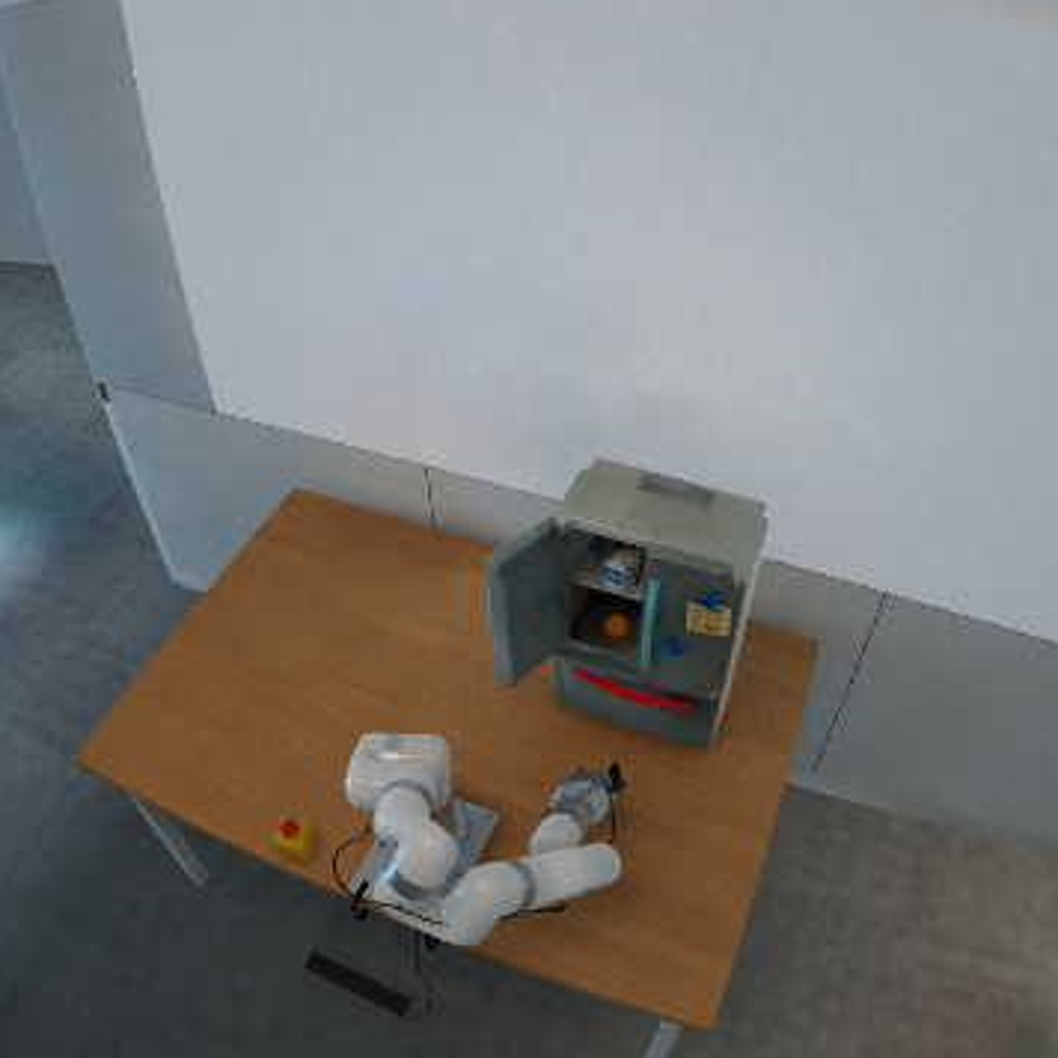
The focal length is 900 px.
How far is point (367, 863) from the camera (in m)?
1.775
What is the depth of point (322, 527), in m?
2.494
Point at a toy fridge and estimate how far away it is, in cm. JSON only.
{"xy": [557, 586], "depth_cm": 173.8}
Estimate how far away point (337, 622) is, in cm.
224.6
